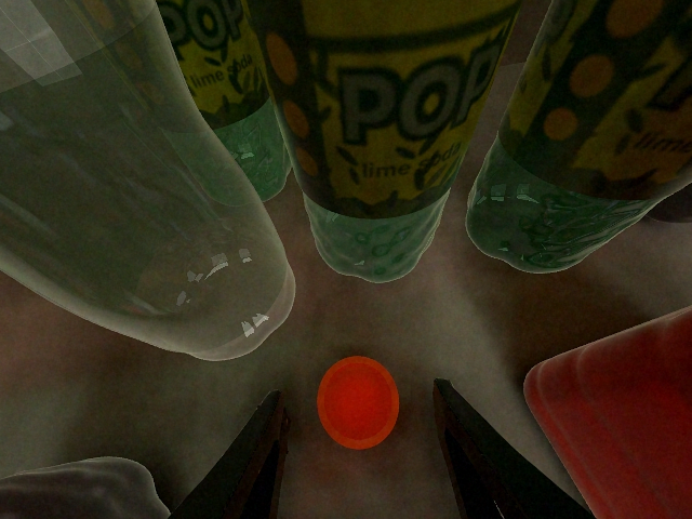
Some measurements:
Out of point (x=43, y=308) and point (x=308, y=435), the one further from the camera is point (x=43, y=308).
Of point (x=587, y=296) and point (x=566, y=481), the more distant from the viewpoint is point (x=587, y=296).
The depth of point (x=442, y=230) is 15.4 cm.
The distance from the camera to point (x=689, y=144) is 6.7 cm.
In this image, the depth of point (x=336, y=423) is roughly 10.6 cm.
